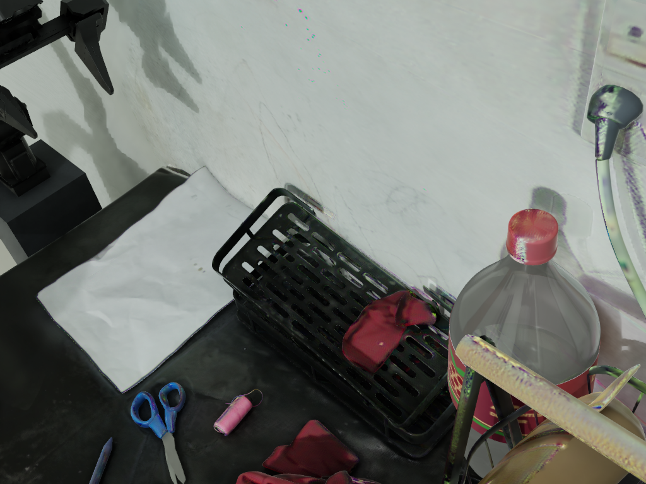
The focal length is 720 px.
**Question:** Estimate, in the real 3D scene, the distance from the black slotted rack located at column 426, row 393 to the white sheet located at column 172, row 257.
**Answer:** about 0.401 metres

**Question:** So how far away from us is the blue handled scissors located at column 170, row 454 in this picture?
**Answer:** about 0.778 metres

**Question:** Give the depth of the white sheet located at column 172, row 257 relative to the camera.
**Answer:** about 0.971 metres

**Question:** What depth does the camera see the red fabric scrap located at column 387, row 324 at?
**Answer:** about 0.801 metres

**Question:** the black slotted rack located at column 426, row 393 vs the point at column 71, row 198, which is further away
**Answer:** the point at column 71, row 198

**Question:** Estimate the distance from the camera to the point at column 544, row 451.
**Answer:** about 0.453 metres

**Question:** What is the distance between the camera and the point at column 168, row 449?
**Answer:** about 0.782 metres

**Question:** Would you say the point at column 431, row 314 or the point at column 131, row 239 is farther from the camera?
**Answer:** the point at column 131, row 239

